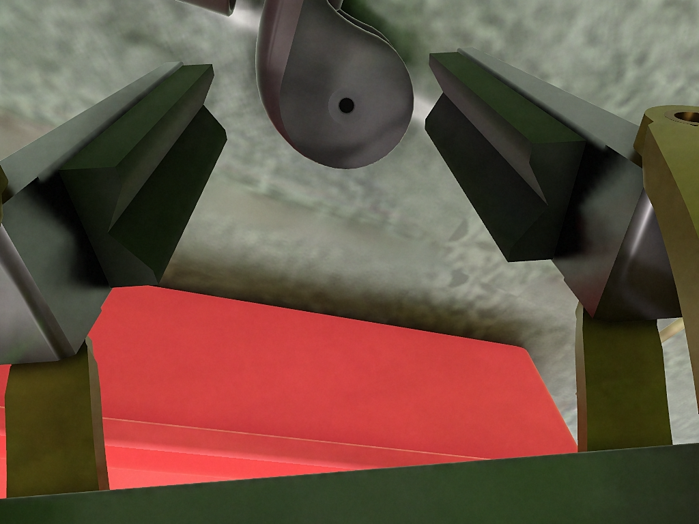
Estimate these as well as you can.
**Question:** Which way must you shift to be aligned with the spot at x=29, y=68: left or right?
Options: left | right
**Answer:** left

**Question:** hmm, the spot at x=209, y=183... left of my hand or right?
Options: left | right
**Answer:** left

**Question:** how much to nudge the hand left or right for the spot at x=203, y=217
Options: 2 in left | 2 in right
**Answer:** 2 in left

